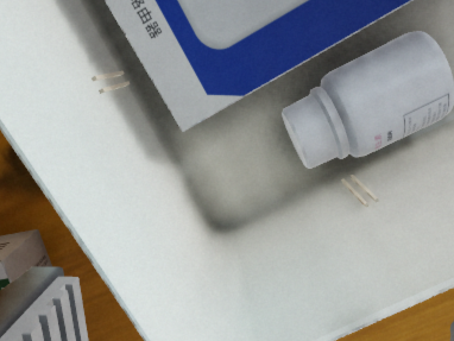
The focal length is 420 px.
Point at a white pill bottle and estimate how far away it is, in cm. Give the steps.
Pixel: (373, 102)
Endpoints: (340, 118), (447, 64)
Size in the image = √((447 − 340)² + (118 − 64)²) = 120 px
Real size ≈ 3.8 cm
Depth = focal length × real size / size in the image = 420 × 3.8 / 120 = 13.3 cm
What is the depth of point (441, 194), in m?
0.136
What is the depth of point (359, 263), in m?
0.125
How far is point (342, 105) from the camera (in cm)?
14.1
